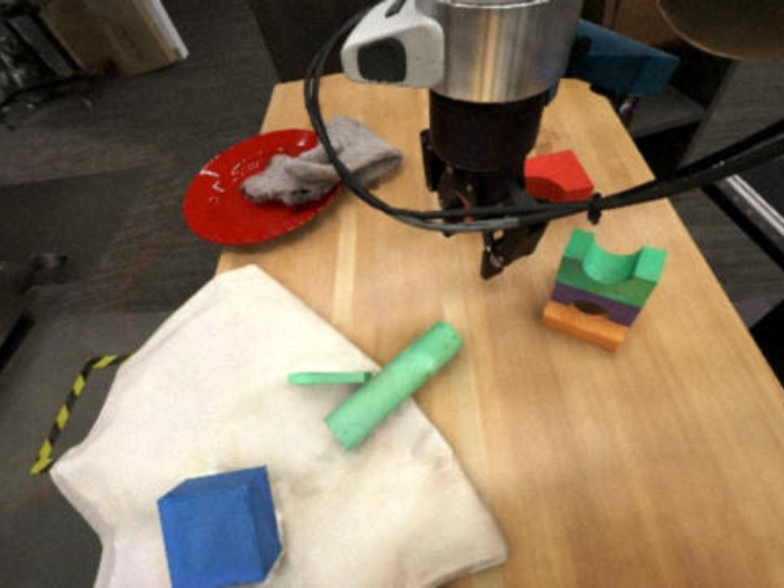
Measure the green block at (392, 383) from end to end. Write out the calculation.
Real size ~ 14.8 cm
Endpoints: (335, 435), (453, 329)
Size in pixels = sqrt((453 - 335)**2 + (435 - 329)**2) = 159 px
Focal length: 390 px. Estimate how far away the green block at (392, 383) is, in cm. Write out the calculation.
Depth = focal length * real size / size in pixels = 390 * 14.8 / 159 = 36.3 cm
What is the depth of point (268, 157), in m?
0.653
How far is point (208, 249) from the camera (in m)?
2.063
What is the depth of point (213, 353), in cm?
44.0
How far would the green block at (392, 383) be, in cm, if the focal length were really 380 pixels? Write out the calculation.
Depth = focal length * real size / size in pixels = 380 * 14.8 / 159 = 35.4 cm
